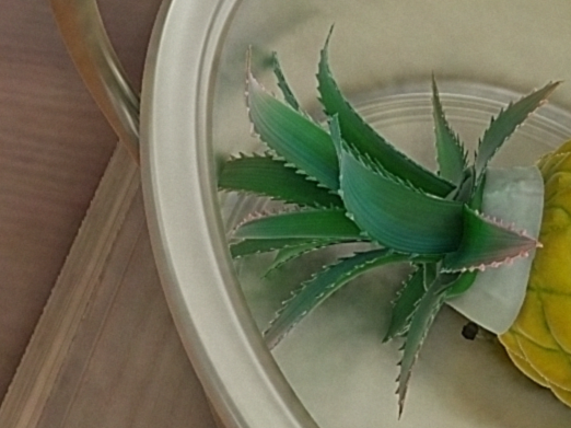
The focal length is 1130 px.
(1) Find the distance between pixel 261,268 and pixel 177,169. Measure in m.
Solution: Around 0.075 meters, point to point.
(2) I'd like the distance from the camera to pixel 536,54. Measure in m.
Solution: Roughly 0.267 meters.
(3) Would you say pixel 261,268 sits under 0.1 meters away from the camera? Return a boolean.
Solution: False
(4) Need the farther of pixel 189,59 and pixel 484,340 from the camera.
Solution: pixel 484,340
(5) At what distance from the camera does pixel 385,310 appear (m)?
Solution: Depth: 0.242 meters.
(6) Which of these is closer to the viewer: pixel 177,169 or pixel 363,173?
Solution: Pixel 177,169, it seems.
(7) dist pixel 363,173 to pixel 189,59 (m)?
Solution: About 0.043 meters.
